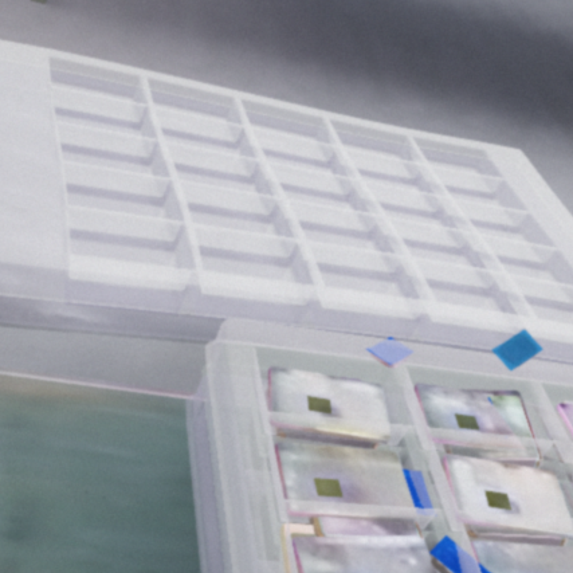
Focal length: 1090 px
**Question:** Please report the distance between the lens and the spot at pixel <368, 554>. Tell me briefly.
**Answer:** 28.2 cm.

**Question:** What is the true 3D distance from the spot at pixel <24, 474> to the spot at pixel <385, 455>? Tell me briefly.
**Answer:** approx 10.8 cm

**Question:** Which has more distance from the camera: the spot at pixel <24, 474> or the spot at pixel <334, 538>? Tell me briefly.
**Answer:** The spot at pixel <24, 474>, by depth.

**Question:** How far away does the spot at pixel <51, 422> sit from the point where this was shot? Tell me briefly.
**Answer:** Close to 35.9 cm.

